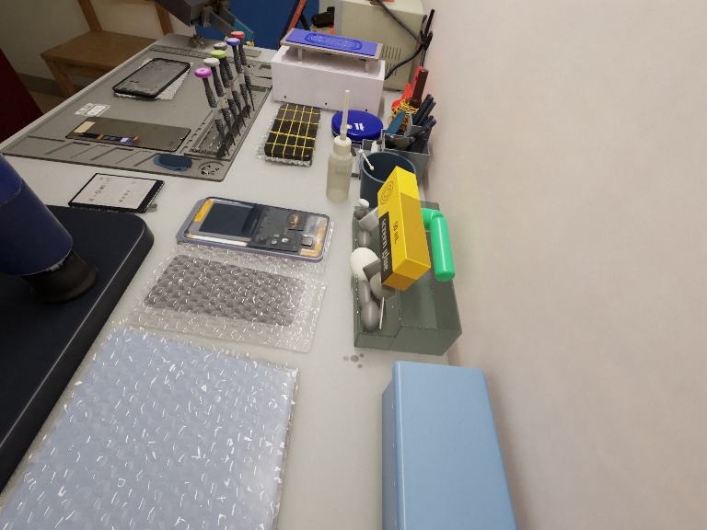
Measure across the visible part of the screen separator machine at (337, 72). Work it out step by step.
True span ≈ 20.7 cm
Edge pixels: (270, 62), (383, 80)
Span in the image = √((383 - 270)² + (80 - 62)²) = 114 px
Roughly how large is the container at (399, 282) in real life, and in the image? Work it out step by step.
True span ≈ 19.3 cm
Edge pixels: (399, 167), (408, 352)
Span in the image = √((408 - 399)² + (352 - 167)²) = 185 px
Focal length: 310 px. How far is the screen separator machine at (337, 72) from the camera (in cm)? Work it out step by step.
Depth = focal length × true span / span in the image = 310 × 20.7 / 114 = 56.3 cm
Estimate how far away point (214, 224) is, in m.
0.371
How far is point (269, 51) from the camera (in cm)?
77.3
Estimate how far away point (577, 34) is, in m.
0.189
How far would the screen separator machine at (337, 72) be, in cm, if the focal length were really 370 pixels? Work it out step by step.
Depth = focal length × true span / span in the image = 370 × 20.7 / 114 = 67.2 cm
